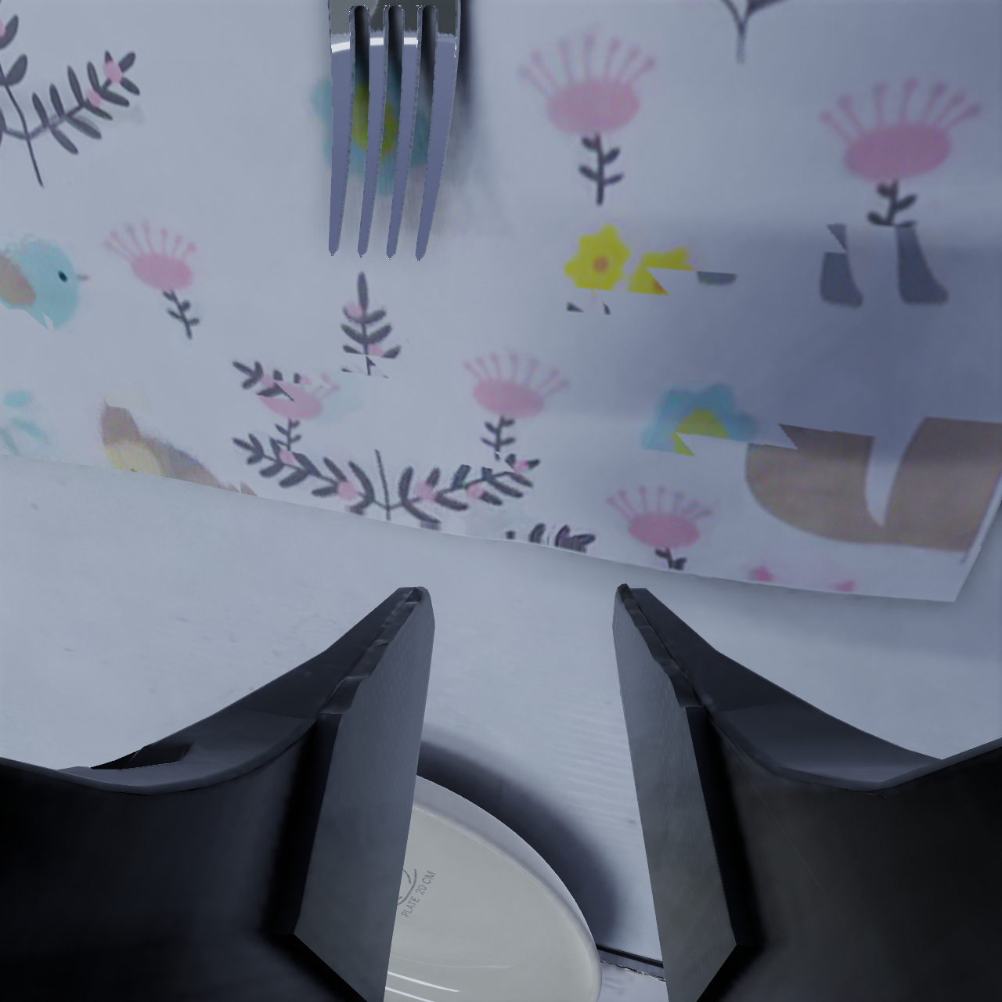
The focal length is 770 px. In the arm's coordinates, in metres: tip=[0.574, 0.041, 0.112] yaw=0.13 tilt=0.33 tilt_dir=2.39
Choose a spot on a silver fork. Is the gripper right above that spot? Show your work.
Silver fork: at (343, 27)
Spot straight below the gripper: (573, 428)
Error right in the image: about -0.045 m
Error up in the image: about 0.086 m
Image right, in the arm's axes = (cos(yaw), sin(yaw)) = (cos(0.13), sin(0.13)) = (0.992, 0.130)
Image up, in the arm's axes = (-sin(yaw), cos(yaw)) = (-0.130, 0.992)
Move = error right * image right + error up * image up = -0.045 * (0.992, 0.130) + 0.086 * (-0.130, 0.992) = (-0.056, 0.079) m
Target = tip + move = (0.574, 0.041) + (-0.056, 0.079) = (0.518, 0.120) m
Length of the move = sqrt((-0.056)^2 + 0.079^2) = 0.097 m
Lined up (within 0.02 m)? 0.097 >= 0.02, so no
